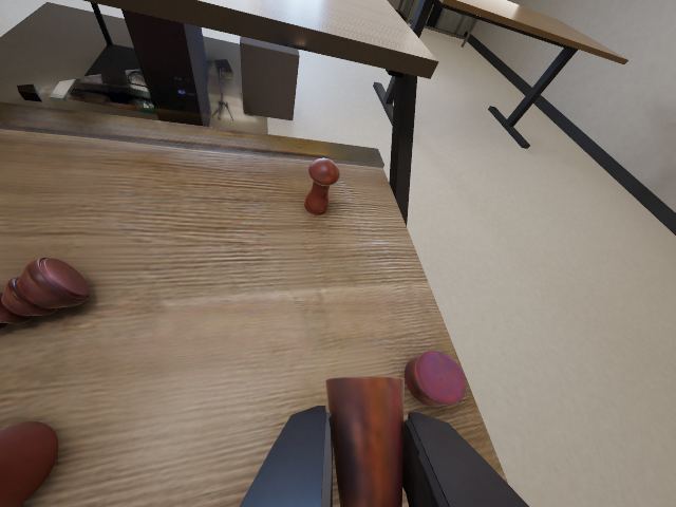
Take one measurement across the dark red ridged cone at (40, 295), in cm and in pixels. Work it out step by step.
Actual size ≈ 3.3 cm
Opposite edges: (29, 262), (47, 314)
Apparent size = sqrt((47 - 29)^2 + (314 - 262)^2) = 55 px
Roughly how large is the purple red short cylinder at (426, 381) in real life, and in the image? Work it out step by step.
Actual size ≈ 4.2 cm
Opposite edges: (407, 388), (461, 370)
Apparent size = sqrt((461 - 407)^2 + (388 - 370)^2) = 57 px
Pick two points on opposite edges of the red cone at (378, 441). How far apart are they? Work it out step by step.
Actual size ≈ 2.0 cm
Opposite edges: (332, 441), (403, 441)
Apparent size = 403 - 332 = 71 px
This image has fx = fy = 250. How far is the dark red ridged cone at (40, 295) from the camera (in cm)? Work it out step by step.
Distance = focal length * actual size / apparent size = 250 * 3.3 / 55 = 15.0 cm
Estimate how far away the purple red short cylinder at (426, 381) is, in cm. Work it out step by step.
Distance = focal length * actual size / apparent size = 250 * 4.2 / 57 = 18.4 cm
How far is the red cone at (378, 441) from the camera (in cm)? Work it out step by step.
Distance = focal length * actual size / apparent size = 250 * 2.0 / 71 = 7.0 cm
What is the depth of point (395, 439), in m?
0.069
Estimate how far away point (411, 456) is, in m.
0.066
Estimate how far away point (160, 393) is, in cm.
15.4
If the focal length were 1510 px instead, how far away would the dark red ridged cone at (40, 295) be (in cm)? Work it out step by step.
Distance = focal length * actual size / apparent size = 1510 * 3.3 / 55 = 90.6 cm
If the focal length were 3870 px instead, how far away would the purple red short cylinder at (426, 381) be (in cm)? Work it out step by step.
Distance = focal length * actual size / apparent size = 3870 * 4.2 / 57 = 285.2 cm
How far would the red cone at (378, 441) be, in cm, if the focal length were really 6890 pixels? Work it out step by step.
Distance = focal length * actual size / apparent size = 6890 * 2.0 / 71 = 194.1 cm
